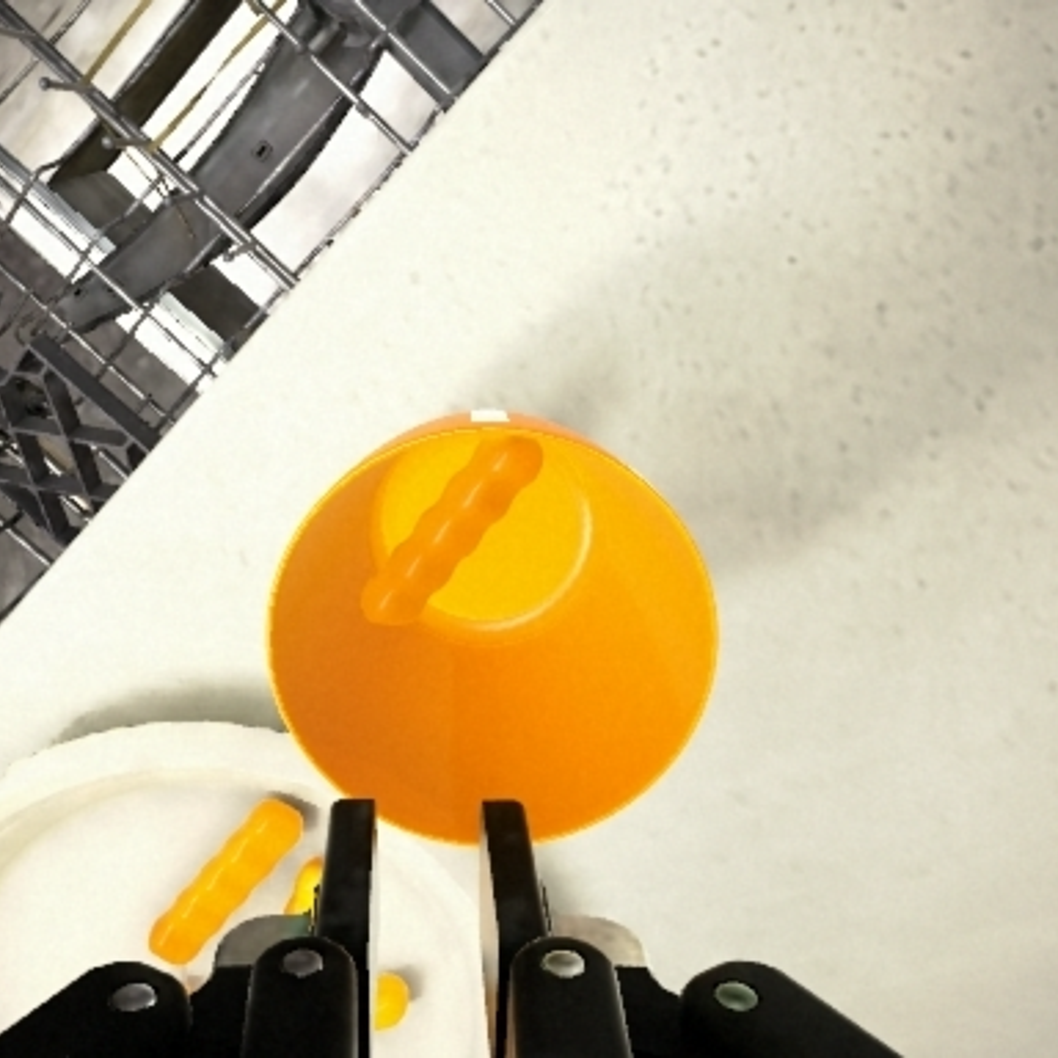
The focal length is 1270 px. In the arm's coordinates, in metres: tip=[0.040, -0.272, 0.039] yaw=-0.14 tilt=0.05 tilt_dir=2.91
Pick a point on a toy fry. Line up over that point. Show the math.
Toy fry: at (257, 855)
Going straight down, the gripper lands at: (442, 613)
Gap right in the picture: about -0.045 m
Gap up in the picture: about -0.063 m
Picture right, in the arm's axes = (cos(yaw), sin(yaw)) = (cos(-0.14), sin(-0.14)) = (0.990, -0.140)
Picture up, in the arm's axes = (-sin(yaw), cos(yaw)) = (0.140, 0.990)
Move = gap right * picture right + gap up * picture up = -0.045 * (0.990, -0.140) + (-0.063) * (0.140, 0.990) = (-0.053, -0.056) m
Goal = tip + move = (0.040, -0.272) + (-0.053, -0.056) = (-0.013, -0.328) m
Length of the move = sqrt((-0.053)^2 + (-0.056)^2) = 0.077 m
Already lined up (within 0.02 m)? 0.077 >= 0.02, so no
